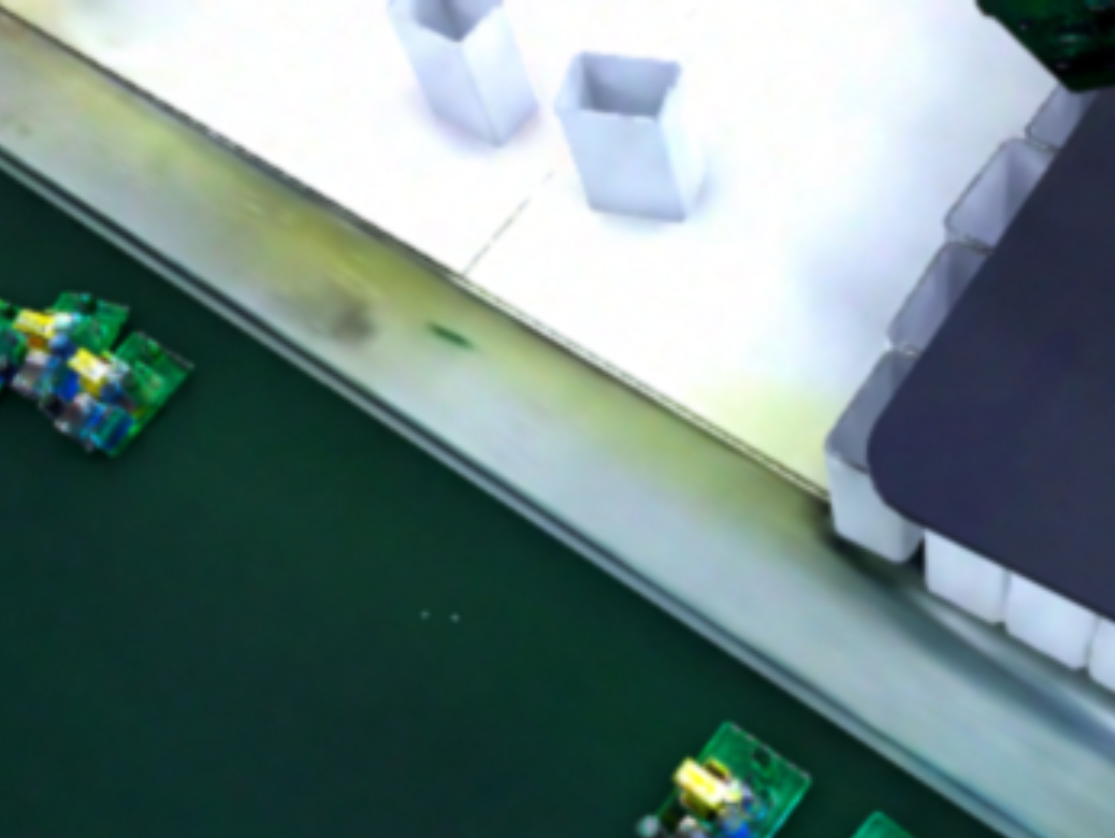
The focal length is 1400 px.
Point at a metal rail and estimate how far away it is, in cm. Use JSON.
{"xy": [1087, 762], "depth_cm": 36.6}
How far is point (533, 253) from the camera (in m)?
0.469
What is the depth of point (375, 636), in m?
0.439
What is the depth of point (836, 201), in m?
0.455
